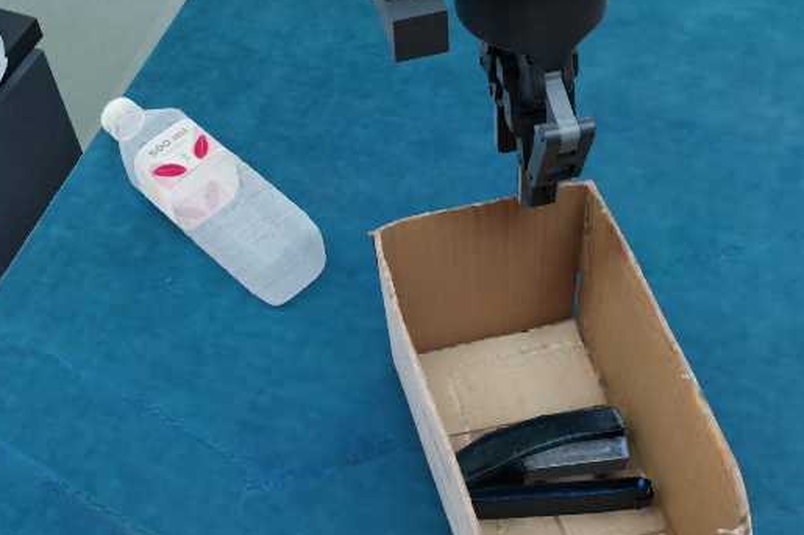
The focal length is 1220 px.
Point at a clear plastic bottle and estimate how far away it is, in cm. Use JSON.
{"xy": [158, 152], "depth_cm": 88.9}
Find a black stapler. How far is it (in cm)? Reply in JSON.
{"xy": [506, 492], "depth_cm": 71.5}
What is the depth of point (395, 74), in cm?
99.7
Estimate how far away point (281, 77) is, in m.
1.009
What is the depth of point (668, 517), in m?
0.711
